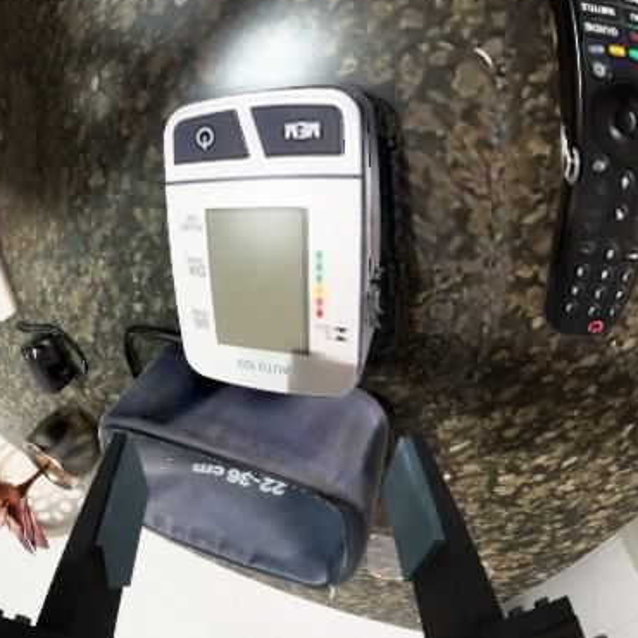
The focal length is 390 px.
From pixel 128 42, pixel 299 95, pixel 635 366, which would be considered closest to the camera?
pixel 299 95

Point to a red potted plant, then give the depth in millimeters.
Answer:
(69,449), 327 millimeters

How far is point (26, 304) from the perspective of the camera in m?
0.295

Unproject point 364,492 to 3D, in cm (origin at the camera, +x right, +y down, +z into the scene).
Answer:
(2.5, 8.6, 18.3)

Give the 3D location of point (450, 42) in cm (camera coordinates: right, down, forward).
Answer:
(5.9, -11.4, 13.0)

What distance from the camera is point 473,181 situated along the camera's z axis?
16.0 centimetres

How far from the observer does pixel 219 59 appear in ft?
0.509

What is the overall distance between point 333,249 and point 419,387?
0.373 feet

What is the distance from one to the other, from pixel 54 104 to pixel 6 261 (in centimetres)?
17.2

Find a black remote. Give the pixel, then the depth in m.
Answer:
(606,256), 0.130 m

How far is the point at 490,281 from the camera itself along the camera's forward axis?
181 mm

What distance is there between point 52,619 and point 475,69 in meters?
0.224

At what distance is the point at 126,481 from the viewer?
0.096 m

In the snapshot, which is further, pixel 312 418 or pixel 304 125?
pixel 312 418

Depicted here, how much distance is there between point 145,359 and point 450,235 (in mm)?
233

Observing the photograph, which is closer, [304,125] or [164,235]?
[304,125]

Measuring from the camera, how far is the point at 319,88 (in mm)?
132

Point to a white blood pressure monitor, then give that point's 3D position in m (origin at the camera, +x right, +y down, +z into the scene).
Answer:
(281, 278), at (-0.015, -0.017, 0.159)

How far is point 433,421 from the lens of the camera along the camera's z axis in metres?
0.236

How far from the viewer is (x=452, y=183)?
0.163 m
